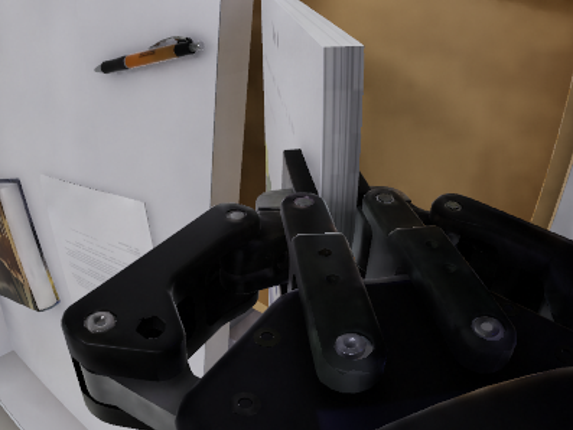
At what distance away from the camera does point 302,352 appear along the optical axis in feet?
0.28

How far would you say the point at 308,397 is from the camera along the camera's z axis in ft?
0.25

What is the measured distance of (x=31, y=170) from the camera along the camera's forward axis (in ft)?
1.90

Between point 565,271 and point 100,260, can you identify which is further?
point 100,260

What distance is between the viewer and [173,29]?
0.35 m

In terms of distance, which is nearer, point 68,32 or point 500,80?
point 500,80

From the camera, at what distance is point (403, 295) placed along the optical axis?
102 millimetres

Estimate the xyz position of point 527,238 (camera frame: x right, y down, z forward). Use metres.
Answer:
(0.061, 0.008, 0.115)

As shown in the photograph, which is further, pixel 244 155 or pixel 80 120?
pixel 244 155

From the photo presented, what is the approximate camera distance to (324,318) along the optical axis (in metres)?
0.09

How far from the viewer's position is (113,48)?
1.299ft

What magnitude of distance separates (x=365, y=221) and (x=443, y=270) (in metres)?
0.04

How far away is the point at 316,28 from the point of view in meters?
0.14

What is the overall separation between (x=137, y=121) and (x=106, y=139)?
5.9 centimetres

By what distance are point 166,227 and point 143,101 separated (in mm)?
117

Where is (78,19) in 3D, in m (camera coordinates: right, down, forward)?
(-0.197, -0.182, 0.411)

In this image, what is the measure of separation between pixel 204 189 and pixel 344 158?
10.72 inches
